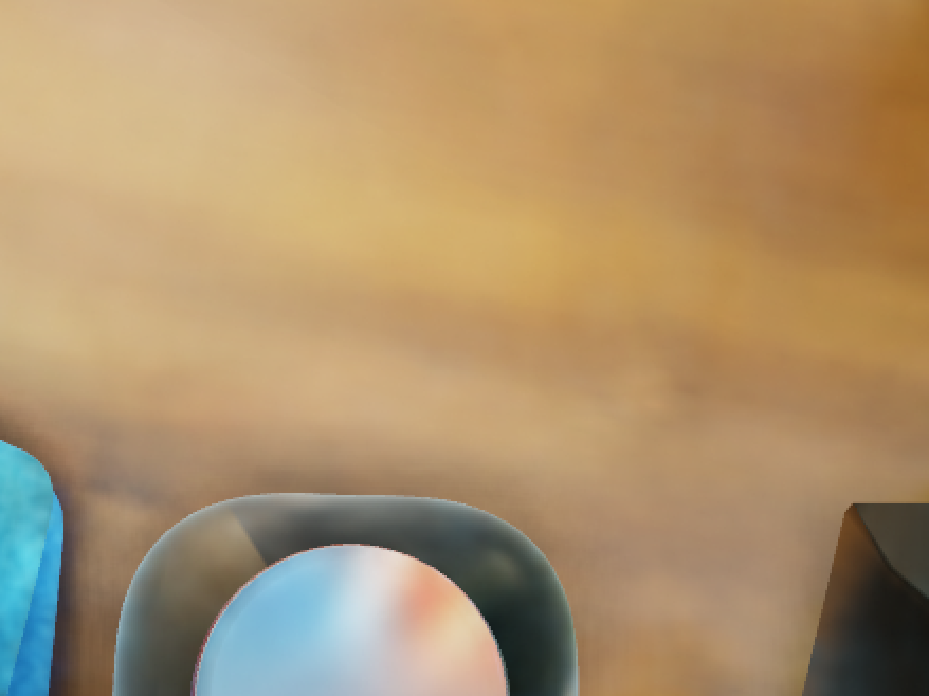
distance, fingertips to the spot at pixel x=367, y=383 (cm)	3.9
